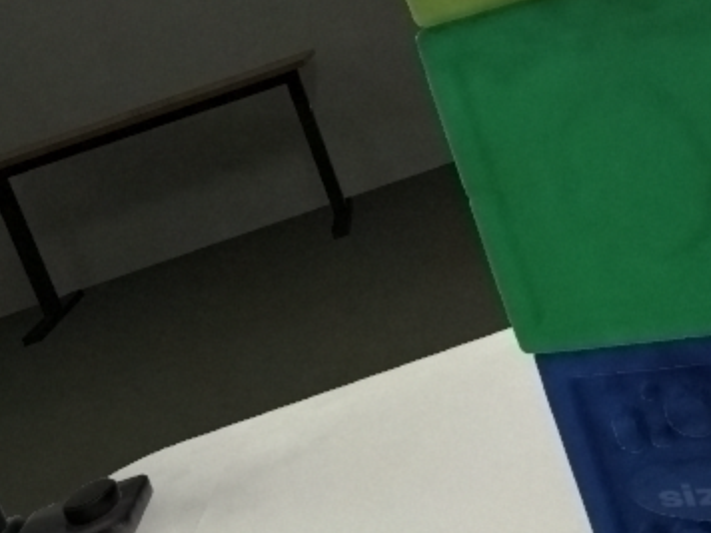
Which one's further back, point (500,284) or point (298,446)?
point (298,446)
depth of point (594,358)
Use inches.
~6.4 inches
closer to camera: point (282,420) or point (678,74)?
point (678,74)
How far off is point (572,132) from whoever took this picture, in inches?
~5.8 inches
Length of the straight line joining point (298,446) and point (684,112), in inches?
~13.5 inches
